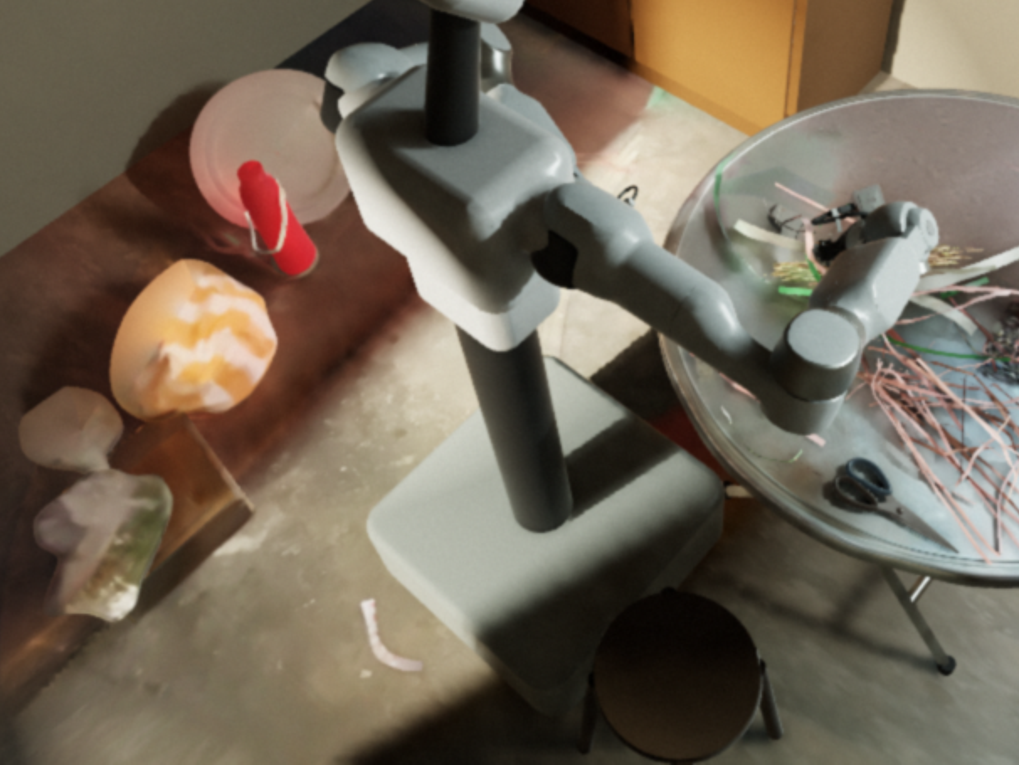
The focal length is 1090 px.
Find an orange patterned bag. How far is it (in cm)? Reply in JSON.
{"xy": [202, 323], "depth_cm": 279.4}
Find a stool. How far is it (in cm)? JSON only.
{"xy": [659, 680], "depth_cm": 190.5}
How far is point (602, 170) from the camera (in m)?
3.252
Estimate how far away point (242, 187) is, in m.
2.871
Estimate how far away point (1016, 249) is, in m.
1.939
